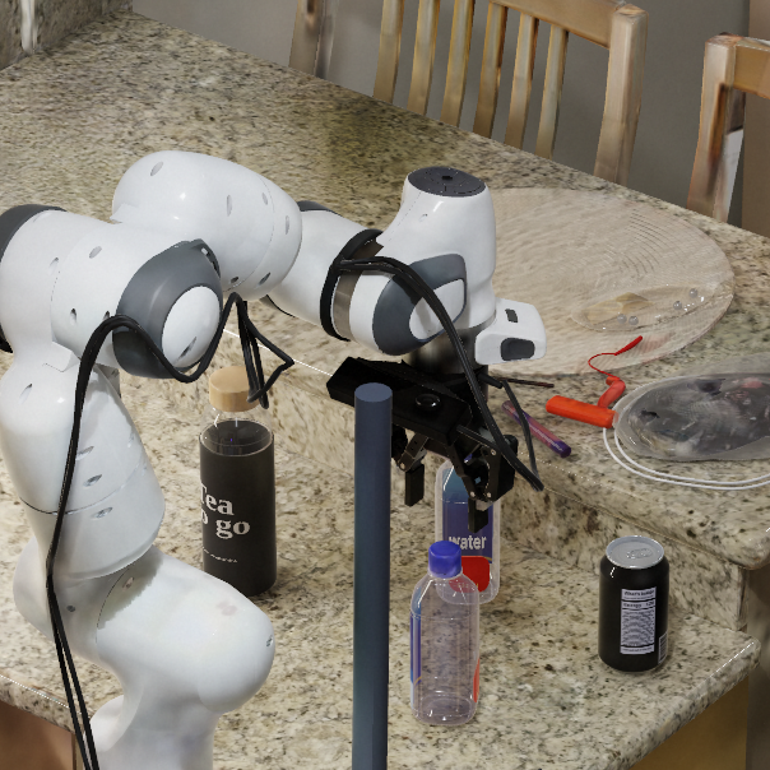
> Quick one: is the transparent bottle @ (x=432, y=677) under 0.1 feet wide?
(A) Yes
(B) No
B
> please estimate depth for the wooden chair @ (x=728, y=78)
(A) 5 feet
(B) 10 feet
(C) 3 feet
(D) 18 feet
D
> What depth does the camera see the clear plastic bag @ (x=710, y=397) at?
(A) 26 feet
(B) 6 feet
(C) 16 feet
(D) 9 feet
C
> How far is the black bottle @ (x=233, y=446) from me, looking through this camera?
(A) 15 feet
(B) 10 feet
A
